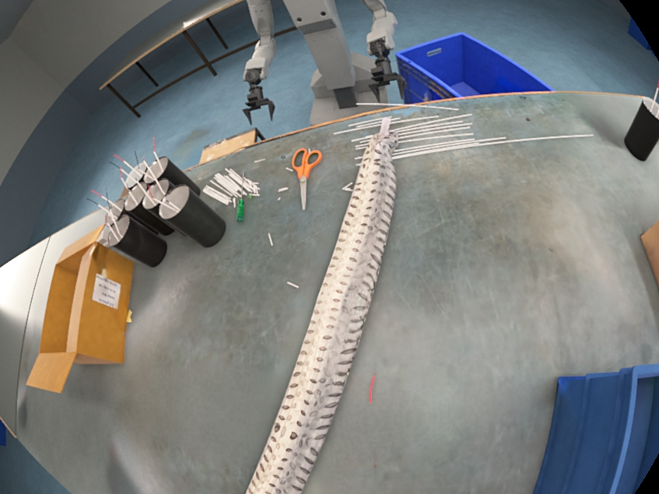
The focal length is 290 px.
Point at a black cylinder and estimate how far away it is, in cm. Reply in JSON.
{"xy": [201, 223], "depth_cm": 66.7}
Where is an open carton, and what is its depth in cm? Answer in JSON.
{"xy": [98, 292], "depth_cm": 69.6}
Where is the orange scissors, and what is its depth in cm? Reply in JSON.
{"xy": [303, 176], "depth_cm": 71.0}
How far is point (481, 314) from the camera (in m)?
0.431
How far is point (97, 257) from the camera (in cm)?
72.0
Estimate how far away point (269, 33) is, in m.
1.241
